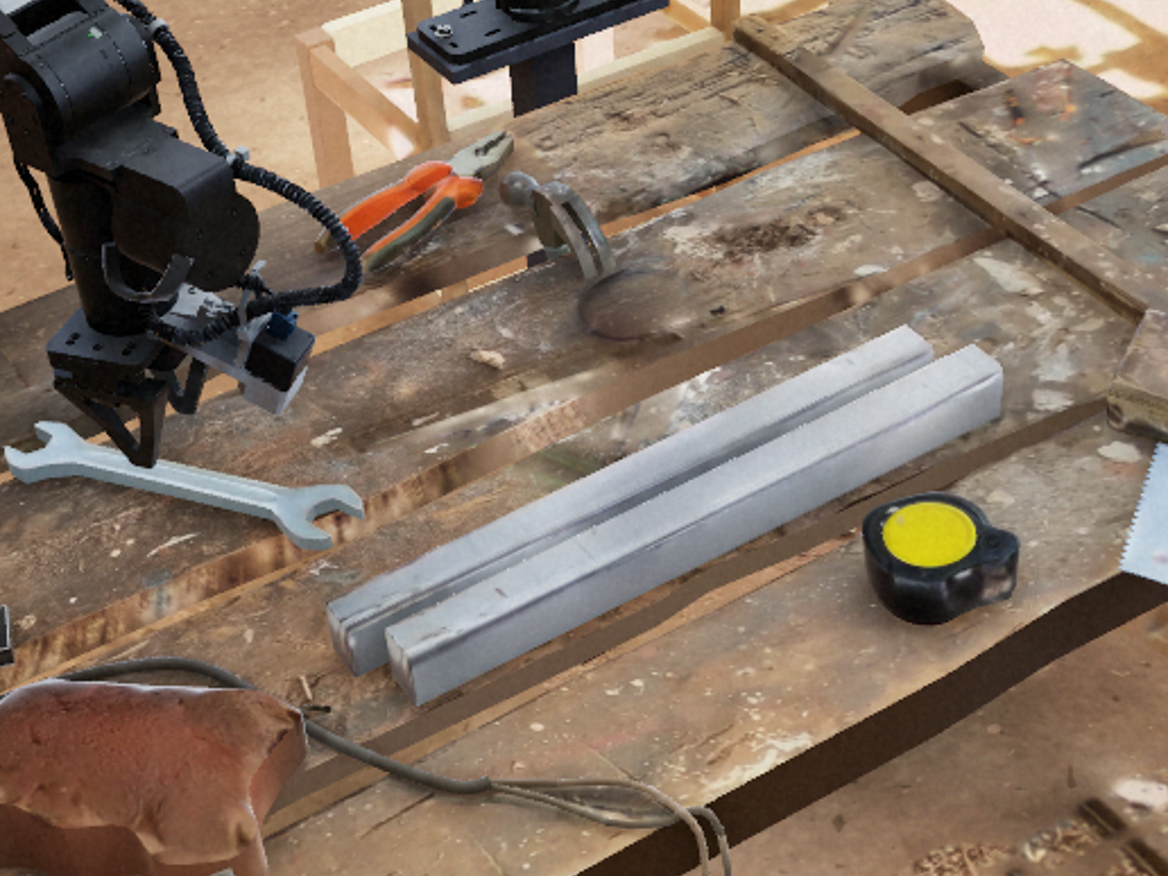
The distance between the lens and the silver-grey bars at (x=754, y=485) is 1.2 metres.
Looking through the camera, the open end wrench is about 1.3 metres away.
